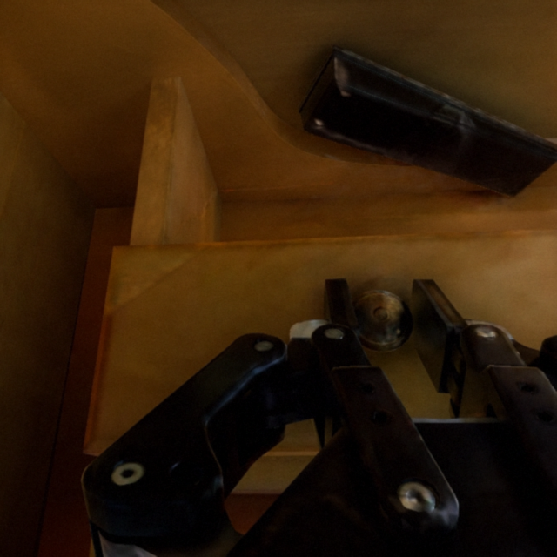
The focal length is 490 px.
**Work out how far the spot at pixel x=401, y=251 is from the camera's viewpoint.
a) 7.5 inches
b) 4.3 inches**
a

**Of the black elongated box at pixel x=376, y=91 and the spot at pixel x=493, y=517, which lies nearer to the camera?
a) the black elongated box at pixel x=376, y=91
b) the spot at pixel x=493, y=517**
b

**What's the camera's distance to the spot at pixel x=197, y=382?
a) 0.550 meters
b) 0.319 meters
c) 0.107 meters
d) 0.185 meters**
c

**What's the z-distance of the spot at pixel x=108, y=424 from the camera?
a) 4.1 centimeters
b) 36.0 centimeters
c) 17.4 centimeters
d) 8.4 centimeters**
c

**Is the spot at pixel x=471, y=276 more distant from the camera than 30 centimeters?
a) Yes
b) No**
b

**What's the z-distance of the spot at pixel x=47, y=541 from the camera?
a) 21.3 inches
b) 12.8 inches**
b

